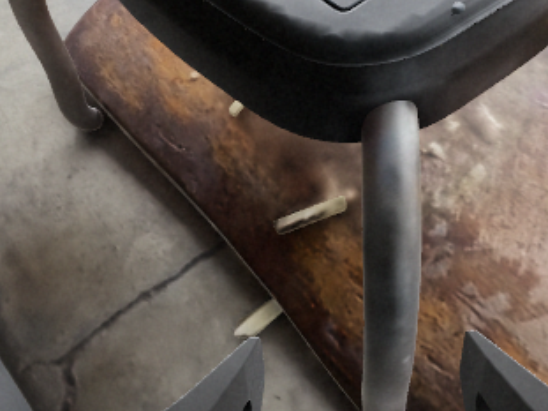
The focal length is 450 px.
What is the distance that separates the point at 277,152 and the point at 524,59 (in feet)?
0.501

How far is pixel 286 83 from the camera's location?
0.447 ft

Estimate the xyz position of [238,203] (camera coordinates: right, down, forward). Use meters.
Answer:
(-0.016, -0.001, 0.276)

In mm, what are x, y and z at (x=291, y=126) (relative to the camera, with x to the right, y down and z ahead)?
(8, -25, 146)

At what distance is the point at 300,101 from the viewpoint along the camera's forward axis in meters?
0.136

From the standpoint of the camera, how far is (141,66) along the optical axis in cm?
33.3

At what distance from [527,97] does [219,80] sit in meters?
0.208

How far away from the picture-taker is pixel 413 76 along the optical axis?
12.8 cm

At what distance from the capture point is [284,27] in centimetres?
13.5

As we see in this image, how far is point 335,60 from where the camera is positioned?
5.08 inches

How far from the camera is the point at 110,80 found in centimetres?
34.1

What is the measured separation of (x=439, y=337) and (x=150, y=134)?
0.222 m

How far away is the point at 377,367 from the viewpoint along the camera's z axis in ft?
0.441
